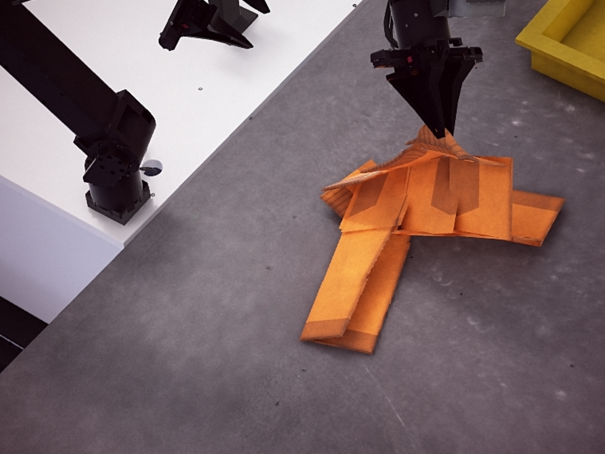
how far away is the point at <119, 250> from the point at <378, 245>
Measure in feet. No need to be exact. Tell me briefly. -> Roughly 2 feet.
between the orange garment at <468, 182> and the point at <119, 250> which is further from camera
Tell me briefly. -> The point at <119, 250> is the more distant one.
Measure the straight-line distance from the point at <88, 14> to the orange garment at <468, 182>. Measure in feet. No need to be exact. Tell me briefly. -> That's roughly 2 feet.
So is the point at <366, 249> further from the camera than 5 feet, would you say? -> Yes.
